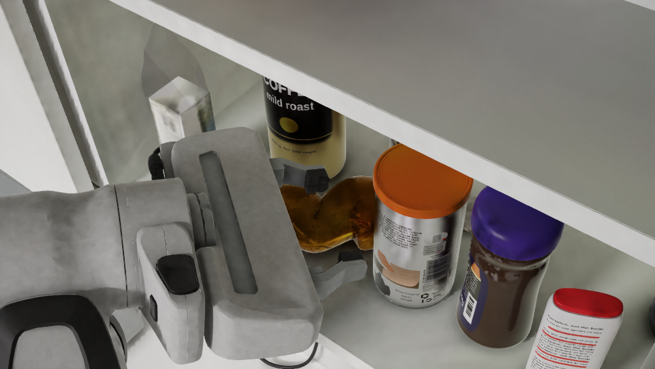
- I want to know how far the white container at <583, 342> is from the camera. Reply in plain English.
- 523 mm, roughly.
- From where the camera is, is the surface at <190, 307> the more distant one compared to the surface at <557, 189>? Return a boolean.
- true
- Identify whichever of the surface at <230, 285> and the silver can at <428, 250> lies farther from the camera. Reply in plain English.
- The silver can at <428, 250>, by depth.
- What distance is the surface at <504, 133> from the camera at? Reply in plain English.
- I'd say 416 mm.
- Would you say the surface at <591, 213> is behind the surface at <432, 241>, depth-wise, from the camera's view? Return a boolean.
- false
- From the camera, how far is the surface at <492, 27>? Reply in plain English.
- Approximately 483 mm.
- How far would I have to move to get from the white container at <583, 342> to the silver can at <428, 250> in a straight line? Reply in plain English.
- Around 130 mm, point to point.
